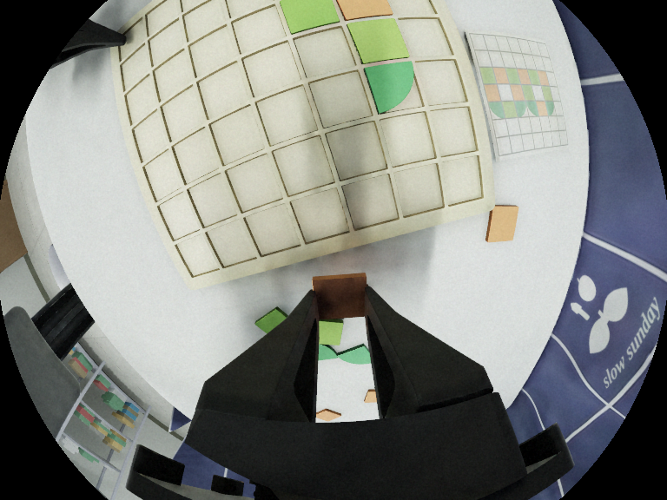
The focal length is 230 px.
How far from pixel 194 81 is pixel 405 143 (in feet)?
0.41

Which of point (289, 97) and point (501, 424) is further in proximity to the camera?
point (289, 97)

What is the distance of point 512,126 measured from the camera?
105 mm

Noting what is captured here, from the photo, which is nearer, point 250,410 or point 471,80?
point 250,410

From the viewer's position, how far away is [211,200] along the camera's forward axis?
12.4cm

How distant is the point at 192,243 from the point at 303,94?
11.5cm

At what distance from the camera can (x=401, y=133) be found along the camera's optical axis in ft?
0.36

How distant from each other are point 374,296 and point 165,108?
160 mm

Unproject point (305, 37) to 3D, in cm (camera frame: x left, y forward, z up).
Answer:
(1.5, 8.5, 11.2)

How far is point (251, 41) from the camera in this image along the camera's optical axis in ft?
0.28

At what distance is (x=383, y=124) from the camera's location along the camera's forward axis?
0.352 ft

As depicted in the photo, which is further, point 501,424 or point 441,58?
point 441,58

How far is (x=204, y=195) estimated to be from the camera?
0.12 m

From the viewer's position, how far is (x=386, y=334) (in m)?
0.07

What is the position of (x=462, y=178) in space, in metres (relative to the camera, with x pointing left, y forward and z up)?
(-0.076, 0.119, 0.043)

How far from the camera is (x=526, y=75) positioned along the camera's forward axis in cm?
8.7

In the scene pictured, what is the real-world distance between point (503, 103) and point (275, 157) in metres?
0.15
